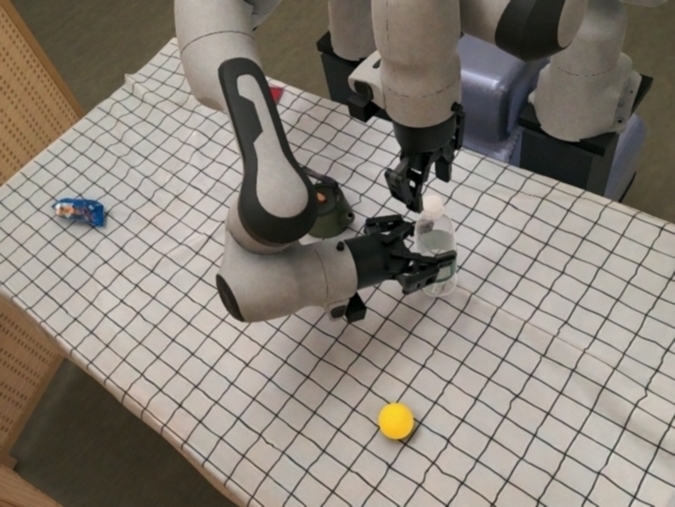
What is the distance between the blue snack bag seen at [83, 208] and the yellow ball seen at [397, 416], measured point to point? 0.75 meters
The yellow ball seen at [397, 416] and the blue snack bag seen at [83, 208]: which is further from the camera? The blue snack bag
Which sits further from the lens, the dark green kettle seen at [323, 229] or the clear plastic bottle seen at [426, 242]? The dark green kettle
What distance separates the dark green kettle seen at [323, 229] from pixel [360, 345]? 0.23 meters
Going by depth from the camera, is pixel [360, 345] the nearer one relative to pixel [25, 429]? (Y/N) Y
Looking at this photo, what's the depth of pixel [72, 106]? 1.97 meters
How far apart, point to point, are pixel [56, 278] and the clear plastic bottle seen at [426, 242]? 0.72 meters
